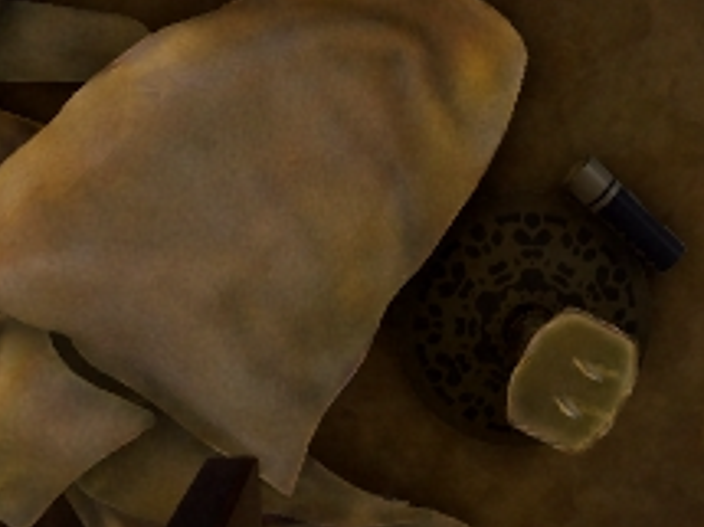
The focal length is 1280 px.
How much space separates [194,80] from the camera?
40.0 cm

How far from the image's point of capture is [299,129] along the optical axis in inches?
16.24

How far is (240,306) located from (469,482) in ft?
0.423

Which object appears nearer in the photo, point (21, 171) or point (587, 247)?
point (21, 171)

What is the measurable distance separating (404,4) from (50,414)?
6.99 inches

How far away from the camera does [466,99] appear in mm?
442

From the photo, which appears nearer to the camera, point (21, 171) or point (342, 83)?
point (21, 171)

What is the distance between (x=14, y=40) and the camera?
17.43 inches

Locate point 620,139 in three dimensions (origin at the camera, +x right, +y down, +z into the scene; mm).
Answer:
(97, -45, 456)

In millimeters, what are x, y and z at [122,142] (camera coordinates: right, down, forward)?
(-66, -35, 382)

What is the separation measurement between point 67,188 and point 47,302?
0.108ft

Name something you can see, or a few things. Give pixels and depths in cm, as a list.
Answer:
- pale yellow octagonal plug (584, 394): 37.8 cm
- white cloth (325, 194): 41.8 cm

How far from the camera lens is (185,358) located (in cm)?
39.6

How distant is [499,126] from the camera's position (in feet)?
1.454

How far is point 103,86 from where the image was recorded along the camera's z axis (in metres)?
0.397

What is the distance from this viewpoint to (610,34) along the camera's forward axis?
1.477 feet

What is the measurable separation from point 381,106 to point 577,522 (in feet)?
0.576
